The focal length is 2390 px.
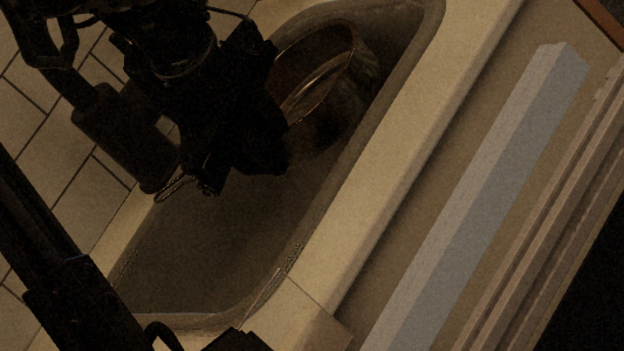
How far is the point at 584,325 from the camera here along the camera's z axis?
51.40 inches

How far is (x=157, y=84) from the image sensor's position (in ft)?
4.23

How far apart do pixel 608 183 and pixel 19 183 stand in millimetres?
270

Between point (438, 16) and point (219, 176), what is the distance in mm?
149

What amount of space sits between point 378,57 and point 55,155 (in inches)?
7.97

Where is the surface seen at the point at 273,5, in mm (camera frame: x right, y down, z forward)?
(-24, -107, 1498)

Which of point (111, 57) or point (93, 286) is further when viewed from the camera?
point (111, 57)

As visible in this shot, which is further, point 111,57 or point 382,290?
point 111,57

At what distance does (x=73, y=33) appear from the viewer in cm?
119.8

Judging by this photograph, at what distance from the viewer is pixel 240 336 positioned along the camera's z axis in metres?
0.91

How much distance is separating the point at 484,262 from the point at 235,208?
20.9 centimetres

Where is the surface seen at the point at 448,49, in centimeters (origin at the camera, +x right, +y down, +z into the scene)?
(7.4, -6.8, 128.7)

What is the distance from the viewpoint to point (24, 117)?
4.665ft

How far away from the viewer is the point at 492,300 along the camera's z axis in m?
1.03

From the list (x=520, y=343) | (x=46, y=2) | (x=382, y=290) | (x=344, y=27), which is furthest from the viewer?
(x=344, y=27)

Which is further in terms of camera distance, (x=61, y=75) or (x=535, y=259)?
(x=61, y=75)

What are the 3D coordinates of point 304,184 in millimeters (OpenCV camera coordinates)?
(-4, 5, 1446)

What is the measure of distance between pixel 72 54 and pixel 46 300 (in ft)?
0.97

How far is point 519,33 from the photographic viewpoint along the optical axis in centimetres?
129.2

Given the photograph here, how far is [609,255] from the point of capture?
1318 millimetres

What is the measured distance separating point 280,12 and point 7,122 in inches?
7.39

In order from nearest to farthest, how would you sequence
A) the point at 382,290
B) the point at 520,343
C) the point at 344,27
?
the point at 520,343, the point at 382,290, the point at 344,27

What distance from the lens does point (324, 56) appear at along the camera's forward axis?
1.40 meters
